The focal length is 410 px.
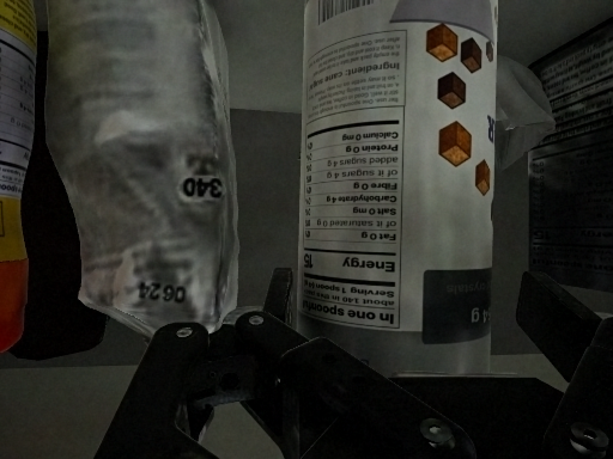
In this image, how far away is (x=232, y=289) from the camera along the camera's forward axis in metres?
0.211

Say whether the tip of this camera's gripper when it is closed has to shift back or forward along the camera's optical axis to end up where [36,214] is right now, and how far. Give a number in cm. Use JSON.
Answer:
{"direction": "forward", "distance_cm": 9.1}

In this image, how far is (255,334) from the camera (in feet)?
0.349

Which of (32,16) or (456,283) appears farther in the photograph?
(32,16)

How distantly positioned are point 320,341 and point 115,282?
106 mm

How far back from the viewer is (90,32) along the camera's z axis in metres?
0.167

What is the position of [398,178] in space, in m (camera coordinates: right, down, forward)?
(0.030, -0.016, 0.132)

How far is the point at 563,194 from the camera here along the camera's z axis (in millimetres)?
256

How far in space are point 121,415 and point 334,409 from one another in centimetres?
4.1

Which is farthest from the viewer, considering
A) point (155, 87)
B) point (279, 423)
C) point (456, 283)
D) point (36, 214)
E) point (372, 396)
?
point (36, 214)

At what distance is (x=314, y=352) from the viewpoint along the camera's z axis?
0.301 ft

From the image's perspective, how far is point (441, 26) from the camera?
0.133m

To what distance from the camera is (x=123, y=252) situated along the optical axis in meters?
0.167

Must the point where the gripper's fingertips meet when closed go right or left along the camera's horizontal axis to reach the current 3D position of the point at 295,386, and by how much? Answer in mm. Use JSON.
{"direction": "left", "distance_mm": 41}

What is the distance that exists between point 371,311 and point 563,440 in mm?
69

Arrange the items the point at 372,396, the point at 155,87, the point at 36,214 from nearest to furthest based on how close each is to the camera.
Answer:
the point at 372,396 < the point at 155,87 < the point at 36,214

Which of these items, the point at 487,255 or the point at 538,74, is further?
the point at 538,74

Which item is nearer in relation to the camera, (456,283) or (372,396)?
(372,396)

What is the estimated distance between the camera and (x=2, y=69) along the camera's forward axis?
158 millimetres

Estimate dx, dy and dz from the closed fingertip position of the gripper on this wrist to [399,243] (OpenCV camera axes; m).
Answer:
(-0.008, -0.015, -0.038)

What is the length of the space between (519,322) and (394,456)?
0.355 ft

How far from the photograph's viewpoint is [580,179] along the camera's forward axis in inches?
9.58

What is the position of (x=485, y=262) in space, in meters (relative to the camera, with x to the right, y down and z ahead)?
(0.063, 0.012, 0.143)

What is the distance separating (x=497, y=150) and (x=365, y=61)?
0.279 metres

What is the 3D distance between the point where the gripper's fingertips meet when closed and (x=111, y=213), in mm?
123

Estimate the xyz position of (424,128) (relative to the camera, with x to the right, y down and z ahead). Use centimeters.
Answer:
(3.8, -3.3, 13.2)

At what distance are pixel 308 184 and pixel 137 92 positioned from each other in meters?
0.079
